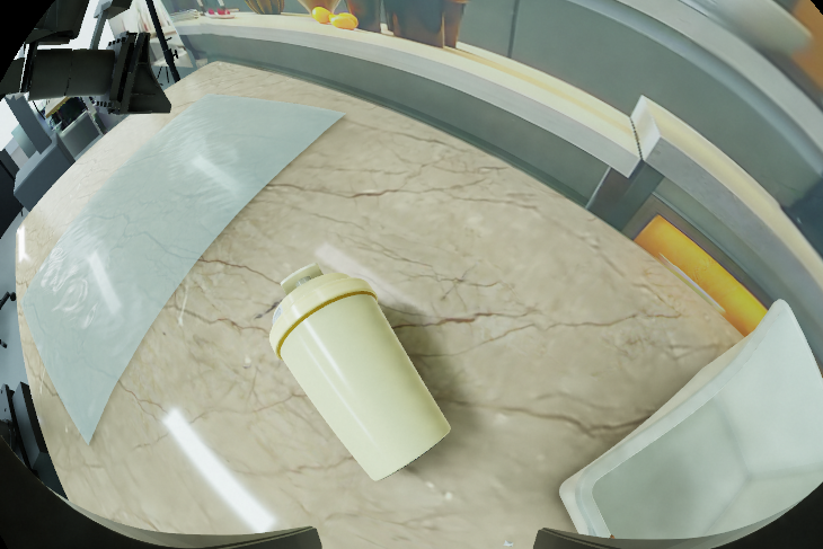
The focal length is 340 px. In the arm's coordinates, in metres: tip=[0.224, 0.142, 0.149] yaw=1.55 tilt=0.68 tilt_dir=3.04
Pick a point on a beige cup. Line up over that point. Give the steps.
Beige cup: pixel (366, 384)
Going straight down, the gripper lands at: (417, 497)
Gap right in the image ≈ -0.033 m
Gap up in the image ≈ 0.075 m
Image right, in the arm's axes = (cos(yaw), sin(yaw)) = (cos(1.55), sin(1.55)) = (0.021, 1.000)
Image up, in the arm's axes = (-sin(yaw), cos(yaw)) = (-1.000, 0.021)
Move = gap right × image right + gap up × image up = -0.033 × (0.021, 1.000) + 0.075 × (-1.000, 0.021) = (-0.076, -0.031) m
Target = tip + move = (0.224, 0.142) + (-0.076, -0.031) = (0.148, 0.111) m
Length of the move = √((-0.076)² + (-0.031)²) = 0.082 m
Already lined up (within 0.02 m)? 0.082 ≥ 0.02, so no
